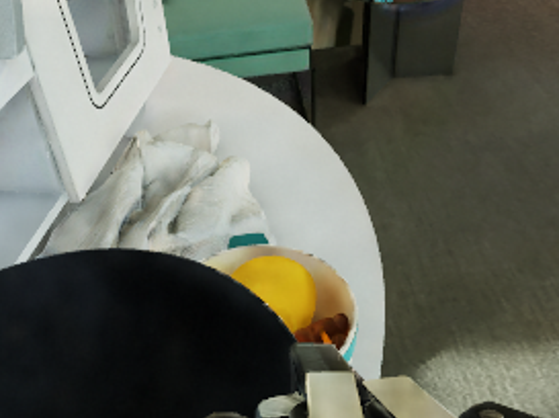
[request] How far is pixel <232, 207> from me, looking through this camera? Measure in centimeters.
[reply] It's 51.5 cm away.
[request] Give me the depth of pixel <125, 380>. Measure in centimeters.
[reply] The camera is 23.6 cm from pixel <125, 380>.
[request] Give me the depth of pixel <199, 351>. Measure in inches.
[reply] 8.8 in, roughly.
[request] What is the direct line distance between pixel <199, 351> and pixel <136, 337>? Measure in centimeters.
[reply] About 2.9 cm.
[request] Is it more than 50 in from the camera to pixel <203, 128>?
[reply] No.
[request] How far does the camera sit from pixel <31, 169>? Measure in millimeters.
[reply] That's 462 mm.
